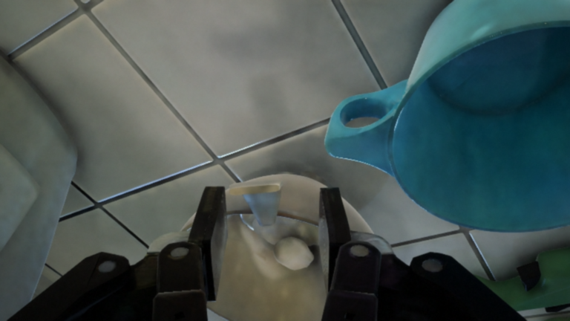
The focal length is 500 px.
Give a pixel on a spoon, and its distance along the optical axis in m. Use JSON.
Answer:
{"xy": [260, 200], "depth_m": 0.172}

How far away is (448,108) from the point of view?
0.240 m

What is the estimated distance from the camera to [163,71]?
262 mm

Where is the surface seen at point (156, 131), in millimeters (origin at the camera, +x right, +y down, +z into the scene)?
(-76, -17, 294)

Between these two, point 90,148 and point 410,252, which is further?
point 410,252

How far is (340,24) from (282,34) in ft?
0.091

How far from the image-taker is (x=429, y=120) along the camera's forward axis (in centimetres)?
22.8

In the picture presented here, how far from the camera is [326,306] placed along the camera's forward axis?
0.111 metres

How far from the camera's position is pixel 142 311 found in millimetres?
133

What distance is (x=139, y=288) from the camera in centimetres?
13.0

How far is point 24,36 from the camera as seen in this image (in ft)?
0.856

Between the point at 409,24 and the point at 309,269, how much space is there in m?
0.177

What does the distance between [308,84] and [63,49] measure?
131 mm

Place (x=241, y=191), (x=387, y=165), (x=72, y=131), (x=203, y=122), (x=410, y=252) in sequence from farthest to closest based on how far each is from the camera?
1. (x=410, y=252)
2. (x=72, y=131)
3. (x=203, y=122)
4. (x=387, y=165)
5. (x=241, y=191)

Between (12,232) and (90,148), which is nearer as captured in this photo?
(12,232)

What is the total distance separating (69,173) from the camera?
30.3cm

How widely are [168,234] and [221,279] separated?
0.174 m

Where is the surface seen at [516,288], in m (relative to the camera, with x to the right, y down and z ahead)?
(0.152, 0.084, 0.325)
